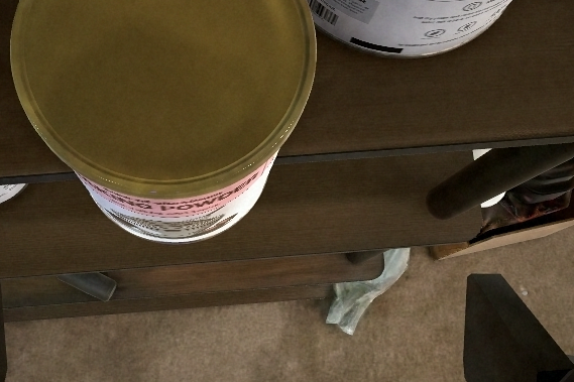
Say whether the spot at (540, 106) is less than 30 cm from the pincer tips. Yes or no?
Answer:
Yes.
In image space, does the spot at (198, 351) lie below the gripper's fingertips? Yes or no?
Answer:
Yes.
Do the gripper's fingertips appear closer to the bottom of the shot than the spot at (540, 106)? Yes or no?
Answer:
Yes.
